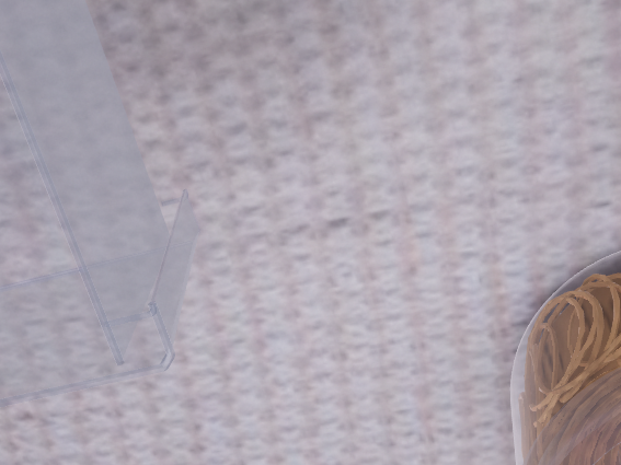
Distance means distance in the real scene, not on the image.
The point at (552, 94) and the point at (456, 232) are 0.044 m apart.
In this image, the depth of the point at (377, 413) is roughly 0.309 m.
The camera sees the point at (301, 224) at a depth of 0.287 m.
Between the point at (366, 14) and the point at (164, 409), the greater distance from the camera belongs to the point at (164, 409).
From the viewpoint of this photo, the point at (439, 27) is 0.264 m away.
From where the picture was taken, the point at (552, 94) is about 0.269 m away.
